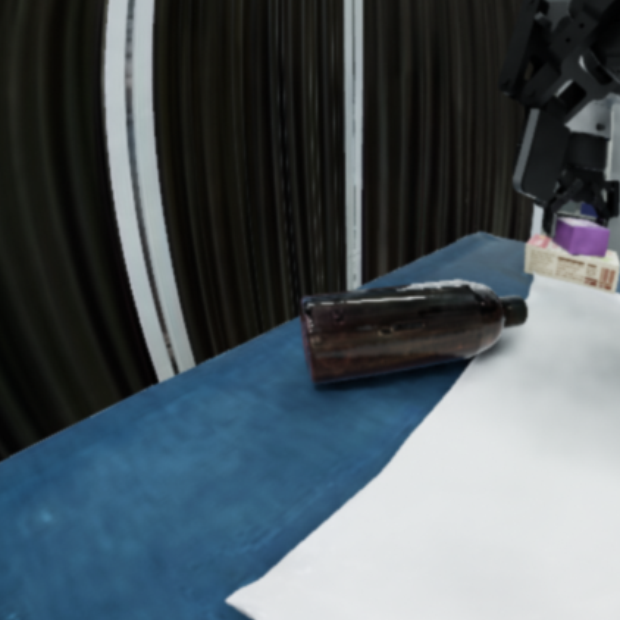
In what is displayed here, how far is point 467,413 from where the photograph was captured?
0.208 meters

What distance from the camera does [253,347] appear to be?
1.026 ft

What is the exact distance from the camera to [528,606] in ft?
0.267

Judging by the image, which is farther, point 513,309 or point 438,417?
point 513,309

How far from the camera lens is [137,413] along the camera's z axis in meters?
0.232

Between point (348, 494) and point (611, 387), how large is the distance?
0.220 metres

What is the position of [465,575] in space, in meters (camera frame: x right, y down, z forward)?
(0.059, 0.108, 0.104)

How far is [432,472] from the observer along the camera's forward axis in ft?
0.554

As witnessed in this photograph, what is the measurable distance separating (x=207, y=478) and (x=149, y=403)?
0.087 meters

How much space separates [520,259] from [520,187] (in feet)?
1.595

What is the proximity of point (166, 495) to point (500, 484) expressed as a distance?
0.607ft

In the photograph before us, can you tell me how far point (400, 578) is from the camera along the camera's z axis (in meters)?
0.110

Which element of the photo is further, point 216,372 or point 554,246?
point 554,246

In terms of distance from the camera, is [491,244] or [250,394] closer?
[250,394]

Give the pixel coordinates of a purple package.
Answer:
(567, 229)

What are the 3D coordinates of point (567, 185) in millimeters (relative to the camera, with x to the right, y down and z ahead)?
(362, -182, 385)

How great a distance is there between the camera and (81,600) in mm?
106

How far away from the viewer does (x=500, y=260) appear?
0.517 m

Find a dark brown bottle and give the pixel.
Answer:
[366, 338]
